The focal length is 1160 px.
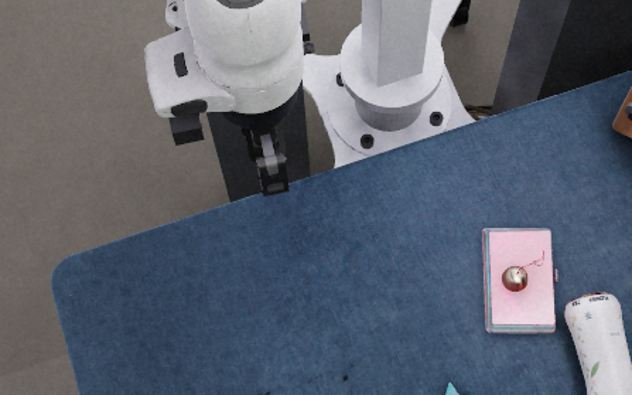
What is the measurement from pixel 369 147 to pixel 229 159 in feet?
1.024

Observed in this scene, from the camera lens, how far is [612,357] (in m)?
1.295

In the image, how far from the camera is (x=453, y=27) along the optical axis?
2308 millimetres

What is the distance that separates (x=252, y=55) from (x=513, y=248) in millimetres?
622

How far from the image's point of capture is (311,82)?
2.071 m

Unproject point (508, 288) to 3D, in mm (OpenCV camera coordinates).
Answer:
(226, 107, 1374)

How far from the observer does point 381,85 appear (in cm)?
188.0

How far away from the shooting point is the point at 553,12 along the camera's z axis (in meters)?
1.620

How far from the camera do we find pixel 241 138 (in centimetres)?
172.9

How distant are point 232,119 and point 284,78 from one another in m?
0.092

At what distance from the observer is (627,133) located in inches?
56.73

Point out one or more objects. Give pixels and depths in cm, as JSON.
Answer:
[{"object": "white bottle", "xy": [586, 315], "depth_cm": 131.3}]

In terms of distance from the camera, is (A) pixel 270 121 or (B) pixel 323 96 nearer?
(A) pixel 270 121

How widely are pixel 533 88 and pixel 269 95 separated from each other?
952 millimetres

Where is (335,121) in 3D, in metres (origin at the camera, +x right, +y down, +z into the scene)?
(0.035, -0.134, 2.032)

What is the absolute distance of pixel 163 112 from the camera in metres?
0.952

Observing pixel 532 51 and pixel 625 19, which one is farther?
pixel 532 51

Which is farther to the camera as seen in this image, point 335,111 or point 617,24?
point 335,111
